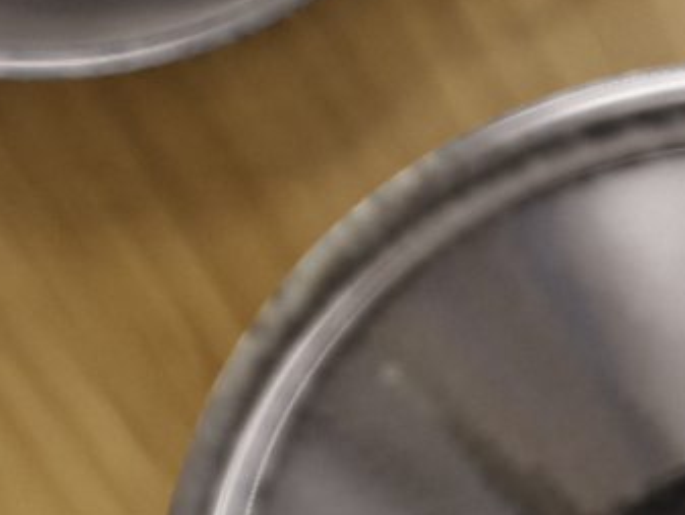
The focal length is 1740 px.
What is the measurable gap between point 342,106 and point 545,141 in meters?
0.088

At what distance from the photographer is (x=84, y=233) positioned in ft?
0.841

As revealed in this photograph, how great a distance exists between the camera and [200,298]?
0.258m

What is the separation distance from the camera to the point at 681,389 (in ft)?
0.546

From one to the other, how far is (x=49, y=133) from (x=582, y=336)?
11.0 cm

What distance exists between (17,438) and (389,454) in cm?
10.6

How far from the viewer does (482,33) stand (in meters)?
0.247

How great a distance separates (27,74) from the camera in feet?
0.636

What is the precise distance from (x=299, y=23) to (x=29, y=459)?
7.8 centimetres

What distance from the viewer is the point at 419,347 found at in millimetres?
172

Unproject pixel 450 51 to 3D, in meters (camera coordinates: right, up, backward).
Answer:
(0.015, 0.029, -0.248)

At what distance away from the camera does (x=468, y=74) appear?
24.8 centimetres

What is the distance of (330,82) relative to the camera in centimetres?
25.0

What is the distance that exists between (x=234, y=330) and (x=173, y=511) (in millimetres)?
84

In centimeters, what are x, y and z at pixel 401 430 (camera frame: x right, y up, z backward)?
(0.6, -1.7, -17.3)

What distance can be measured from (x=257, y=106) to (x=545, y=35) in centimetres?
4.2

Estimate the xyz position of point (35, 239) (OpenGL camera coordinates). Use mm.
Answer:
(-45, 3, -257)

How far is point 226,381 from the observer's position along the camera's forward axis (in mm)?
173
